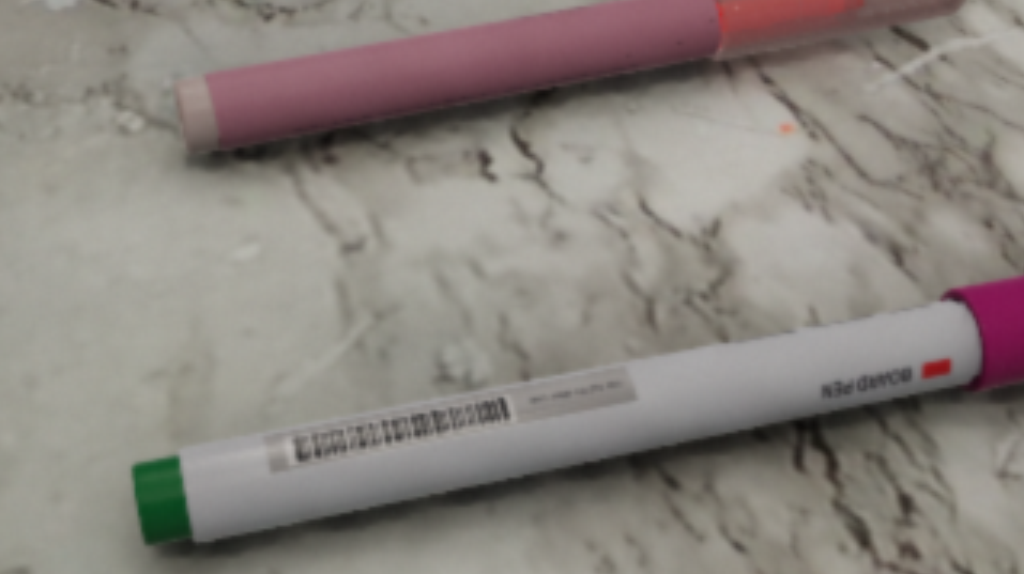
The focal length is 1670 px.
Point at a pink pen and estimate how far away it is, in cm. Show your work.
Pixel: (428, 65)
Edge pixels: (177, 118), (721, 19)
Apparent span = sqrt((721 - 177)^2 + (118 - 19)^2) = 553 px
Physical span: about 7.9 cm
Depth = focal length * physical span / apparent span = 1670 * 7.9 / 553 = 23.9 cm
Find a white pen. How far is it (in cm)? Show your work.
Pixel: (589, 431)
Edge pixels: (138, 505), (978, 338)
Apparent span = sqrt((978 - 138)^2 + (505 - 338)^2) = 856 px
Physical span: about 9.7 cm
Depth = focal length * physical span / apparent span = 1670 * 9.7 / 856 = 18.9 cm
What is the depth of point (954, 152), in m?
0.242
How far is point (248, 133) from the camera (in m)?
0.227
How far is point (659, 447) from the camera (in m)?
0.197
